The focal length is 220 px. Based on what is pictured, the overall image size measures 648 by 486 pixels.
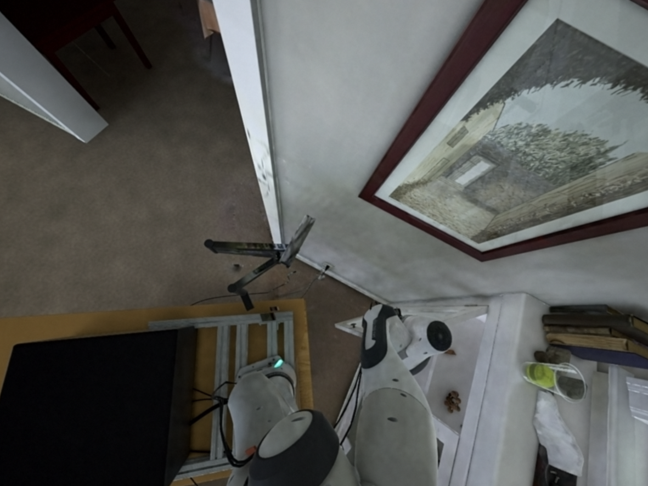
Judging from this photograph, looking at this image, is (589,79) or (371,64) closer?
(589,79)

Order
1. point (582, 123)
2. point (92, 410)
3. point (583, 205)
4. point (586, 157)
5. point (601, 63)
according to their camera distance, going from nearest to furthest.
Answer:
point (601, 63)
point (582, 123)
point (586, 157)
point (583, 205)
point (92, 410)

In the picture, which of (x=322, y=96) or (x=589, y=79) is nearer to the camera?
(x=589, y=79)

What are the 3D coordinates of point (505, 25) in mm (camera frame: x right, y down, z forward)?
(218, -260, 260)

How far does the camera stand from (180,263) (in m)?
1.76

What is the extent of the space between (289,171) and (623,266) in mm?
922

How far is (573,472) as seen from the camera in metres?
0.58

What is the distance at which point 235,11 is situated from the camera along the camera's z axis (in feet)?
1.29

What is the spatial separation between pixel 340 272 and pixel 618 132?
1.51m

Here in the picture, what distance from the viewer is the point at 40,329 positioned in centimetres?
77.6

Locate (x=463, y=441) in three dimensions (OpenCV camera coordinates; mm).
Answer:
(465, 662, 717)

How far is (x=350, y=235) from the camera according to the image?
1.04m

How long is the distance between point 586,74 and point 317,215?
0.82 meters

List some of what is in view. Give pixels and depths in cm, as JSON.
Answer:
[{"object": "clear plastic cup", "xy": [571, 390], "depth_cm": 60.2}, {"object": "small worn book", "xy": [568, 330], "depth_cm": 67.2}, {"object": "computer", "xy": [109, 452], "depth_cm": 58.7}, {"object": "white crumpled sheet", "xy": [568, 448], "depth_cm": 59.4}, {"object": "navy book", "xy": [585, 346], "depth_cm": 63.2}]

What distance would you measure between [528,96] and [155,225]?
7.471 feet

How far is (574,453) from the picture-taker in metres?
0.59

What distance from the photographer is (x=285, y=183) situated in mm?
885

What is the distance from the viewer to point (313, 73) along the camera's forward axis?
1.447ft
